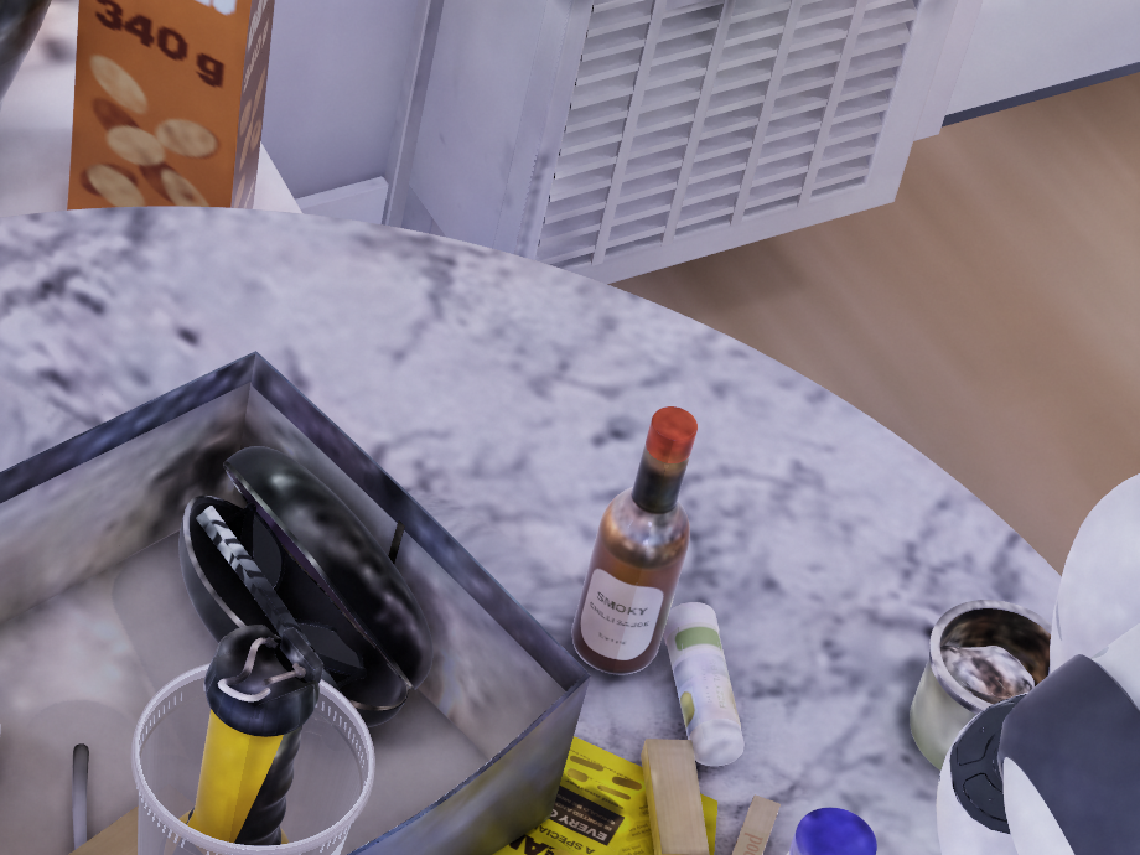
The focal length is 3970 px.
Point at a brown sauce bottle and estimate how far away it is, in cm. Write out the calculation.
Location: (615, 635)
Endpoints: (592, 549), (680, 573)
Size in the image = sqrt((680 - 592)**2 + (573 - 549)**2) = 91 px
True size ~ 4.8 cm
Distance = focal length * true size / size in the image = 3970 * 4.8 / 91 = 209.4 cm
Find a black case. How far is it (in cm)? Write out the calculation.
Location: (298, 498)
Endpoints: (249, 447), (408, 691)
Size in the image = sqrt((408 - 249)**2 + (691 - 447)**2) = 291 px
True size ~ 15.3 cm
Distance = focal length * true size / size in the image = 3970 * 15.3 / 291 = 208.7 cm
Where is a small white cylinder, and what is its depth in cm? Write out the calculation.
Location: (699, 625)
Endpoints: (677, 690), (729, 678)
Size in the image = sqrt((729 - 677)**2 + (690 - 678)**2) = 53 px
True size ~ 2.8 cm
Distance = focal length * true size / size in the image = 3970 * 2.8 / 53 = 209.7 cm
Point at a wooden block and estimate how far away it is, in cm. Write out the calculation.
Location: (668, 809)
Endpoints: (648, 808), (701, 801)
Size in the image = sqrt((701 - 648)**2 + (808 - 801)**2) = 53 px
True size ~ 2.8 cm
Distance = focal length * true size / size in the image = 3970 * 2.8 / 53 = 209.7 cm
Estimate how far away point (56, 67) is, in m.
2.582
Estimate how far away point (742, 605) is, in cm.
218.5
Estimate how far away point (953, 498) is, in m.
2.266
